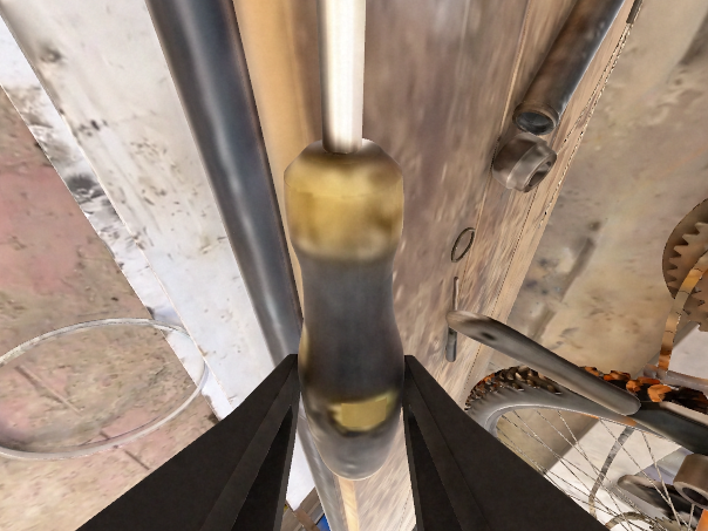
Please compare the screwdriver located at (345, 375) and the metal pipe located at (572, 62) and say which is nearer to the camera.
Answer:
the screwdriver
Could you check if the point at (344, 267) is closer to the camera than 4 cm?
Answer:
no
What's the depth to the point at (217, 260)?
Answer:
53.1 cm
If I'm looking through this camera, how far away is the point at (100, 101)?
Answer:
34.0 cm
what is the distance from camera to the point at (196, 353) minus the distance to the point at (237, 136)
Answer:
102.9 cm
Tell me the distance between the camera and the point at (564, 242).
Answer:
58.9 cm
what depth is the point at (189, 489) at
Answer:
4.8 cm
